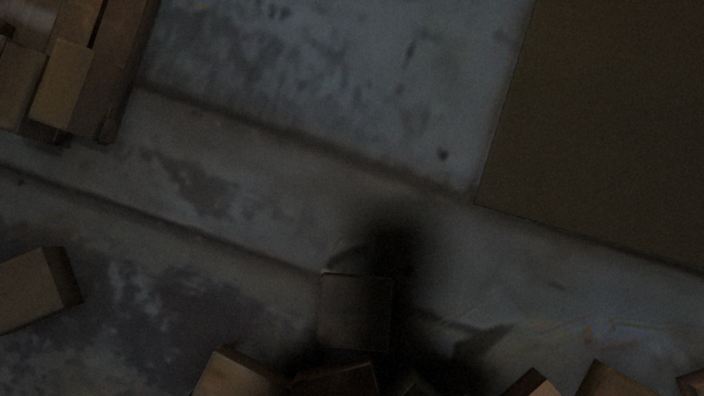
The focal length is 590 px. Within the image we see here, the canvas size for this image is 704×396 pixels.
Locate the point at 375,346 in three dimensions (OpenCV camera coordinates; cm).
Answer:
(0.9, 5.5, 21.6)

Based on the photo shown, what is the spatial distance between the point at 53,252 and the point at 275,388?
10.1cm

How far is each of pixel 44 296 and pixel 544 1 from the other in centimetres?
22.4

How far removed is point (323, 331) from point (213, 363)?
0.139 feet

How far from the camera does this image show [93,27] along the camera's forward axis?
23.0cm

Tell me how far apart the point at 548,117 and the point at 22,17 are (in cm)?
21.2

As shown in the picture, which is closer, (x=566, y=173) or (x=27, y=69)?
(x=27, y=69)

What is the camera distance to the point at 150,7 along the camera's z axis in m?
0.23

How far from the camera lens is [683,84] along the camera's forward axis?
0.753ft

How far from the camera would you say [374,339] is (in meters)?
0.22

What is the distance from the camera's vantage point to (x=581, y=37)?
23.2 centimetres

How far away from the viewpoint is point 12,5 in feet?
0.76

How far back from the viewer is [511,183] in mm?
230

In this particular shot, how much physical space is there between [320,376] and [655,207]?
0.14 metres

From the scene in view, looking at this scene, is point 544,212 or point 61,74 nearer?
point 61,74

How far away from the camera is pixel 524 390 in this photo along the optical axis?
213 millimetres

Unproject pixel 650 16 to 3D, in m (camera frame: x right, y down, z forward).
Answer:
(0.118, -0.072, 0.232)

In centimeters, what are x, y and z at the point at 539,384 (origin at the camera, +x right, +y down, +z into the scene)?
(6.7, 6.6, 20.8)

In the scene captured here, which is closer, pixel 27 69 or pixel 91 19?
pixel 27 69

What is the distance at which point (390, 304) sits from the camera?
21.7cm

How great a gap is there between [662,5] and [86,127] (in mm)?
227
